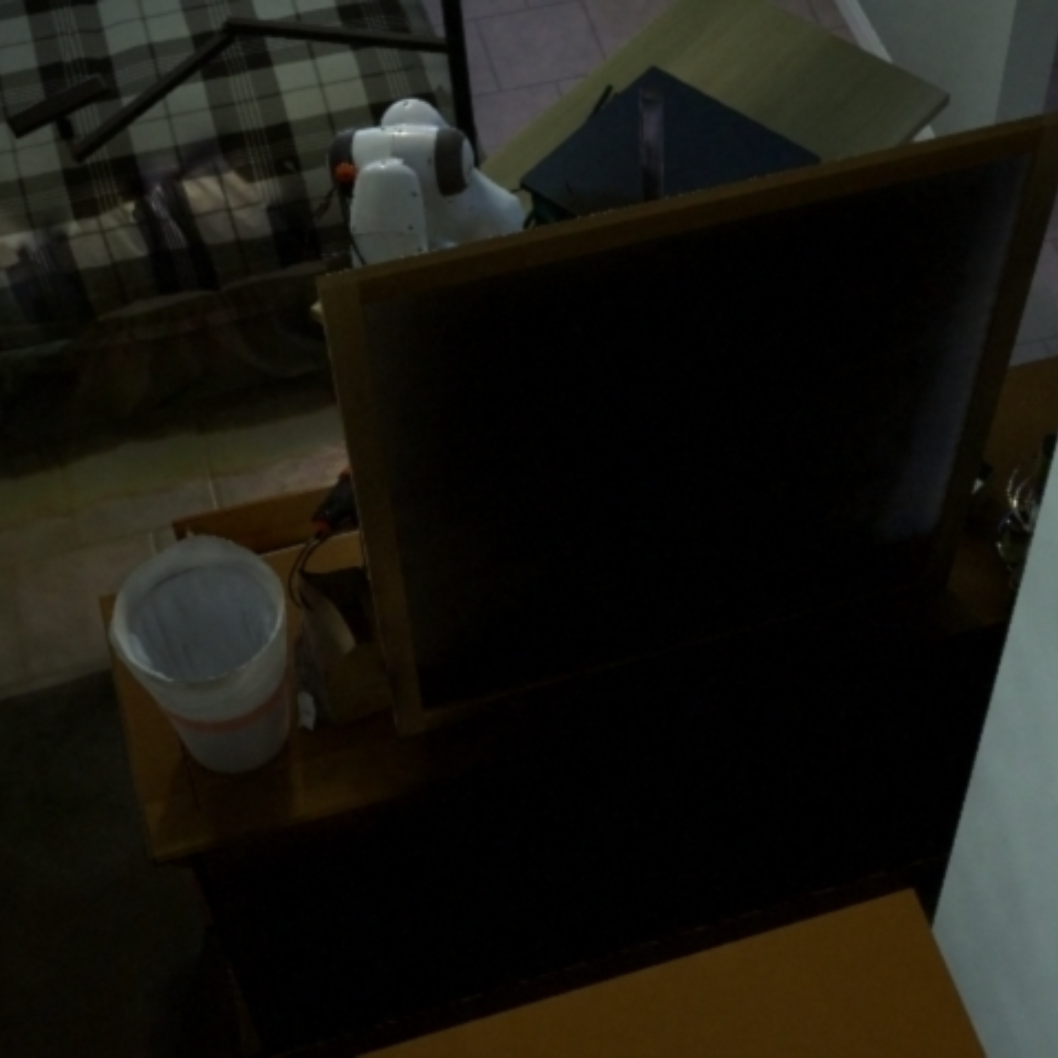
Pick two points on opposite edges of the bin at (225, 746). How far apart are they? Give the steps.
Real size ~ 15.1 cm
Opposite edges: (188, 749), (288, 722)
Apparent size = sqrt((288 - 188)**2 + (749 - 722)**2) = 104 px
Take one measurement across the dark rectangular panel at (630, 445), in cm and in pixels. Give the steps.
Real size ~ 89.9 cm
Opposite edges: (357, 507), (1009, 360)
Apparent size = sqrt((1009 - 357)**2 + (507 - 360)**2) = 668 px
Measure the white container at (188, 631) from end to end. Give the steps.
Real size ~ 27.1 cm
Opposite edges: (152, 559), (271, 707)
Apparent size = sqrt((271 - 152)**2 + (707 - 559)**2) = 190 px
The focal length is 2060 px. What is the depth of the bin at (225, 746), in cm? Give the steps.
Depth = focal length * real size / apparent size = 2060 * 15.1 / 104 = 299.1 cm
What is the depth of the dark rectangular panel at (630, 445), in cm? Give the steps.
Depth = focal length * real size / apparent size = 2060 * 89.9 / 668 = 277.2 cm
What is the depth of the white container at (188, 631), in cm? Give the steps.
Depth = focal length * real size / apparent size = 2060 * 27.1 / 190 = 293.8 cm
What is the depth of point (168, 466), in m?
4.551
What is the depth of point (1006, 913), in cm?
344.2
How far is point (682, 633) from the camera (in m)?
3.173
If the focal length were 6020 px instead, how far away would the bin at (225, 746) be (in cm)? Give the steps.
Depth = focal length * real size / apparent size = 6020 * 15.1 / 104 = 874.1 cm
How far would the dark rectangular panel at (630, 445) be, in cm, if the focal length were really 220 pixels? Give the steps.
Depth = focal length * real size / apparent size = 220 * 89.9 / 668 = 29.6 cm
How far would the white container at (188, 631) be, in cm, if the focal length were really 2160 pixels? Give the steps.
Depth = focal length * real size / apparent size = 2160 * 27.1 / 190 = 308.1 cm
